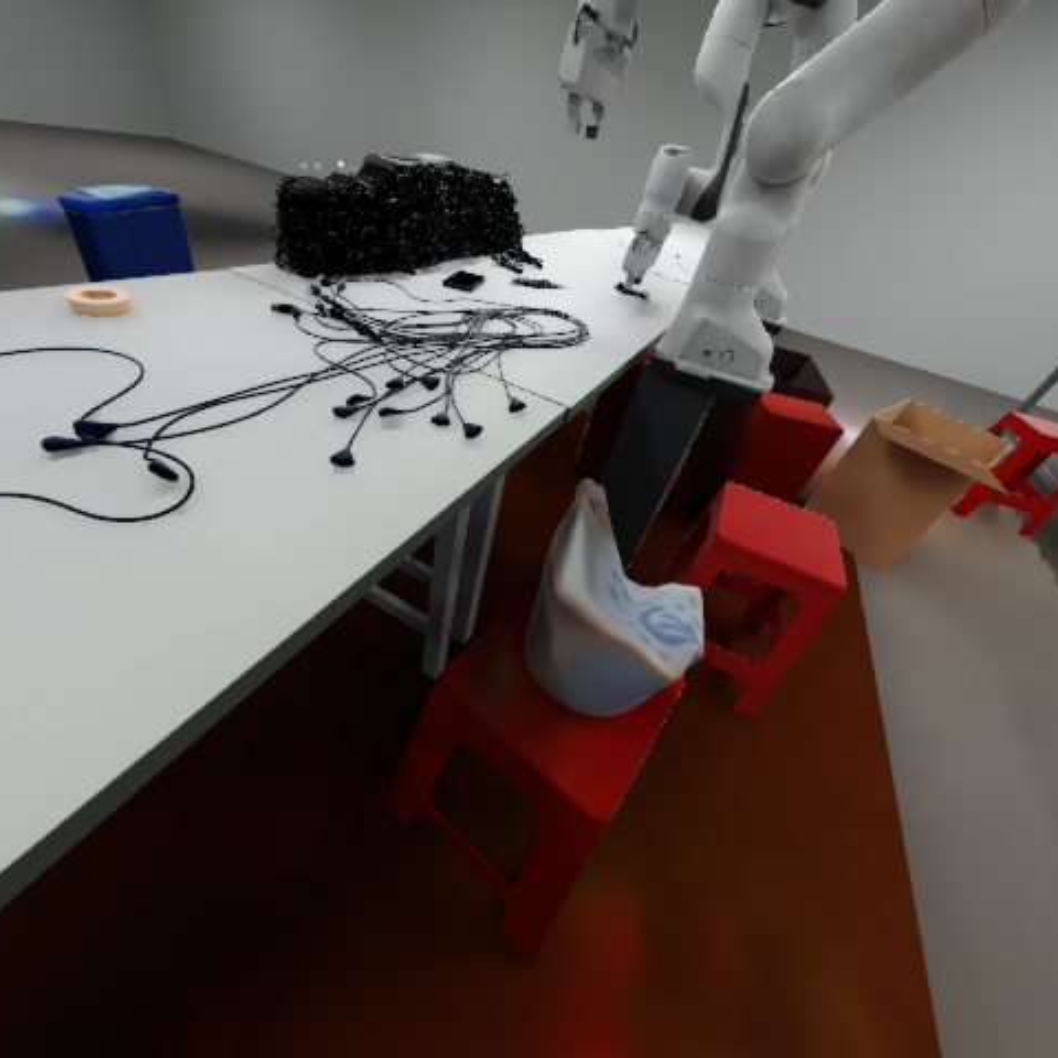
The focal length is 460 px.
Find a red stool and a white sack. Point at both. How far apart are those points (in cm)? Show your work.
Red stool: at (565, 770), depth ≈ 55.1 cm
White sack: at (589, 605), depth ≈ 54.3 cm
Difference across the image ≈ 20.2 cm
Depth difference = 55.1 − 54.3 = 0.8 cm
Total distance = √(difference across the image² + depth difference²) = √(20.2² + 0.8²) = 20.2 cm
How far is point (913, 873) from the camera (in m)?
0.971
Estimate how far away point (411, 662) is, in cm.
113.3
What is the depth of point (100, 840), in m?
0.778
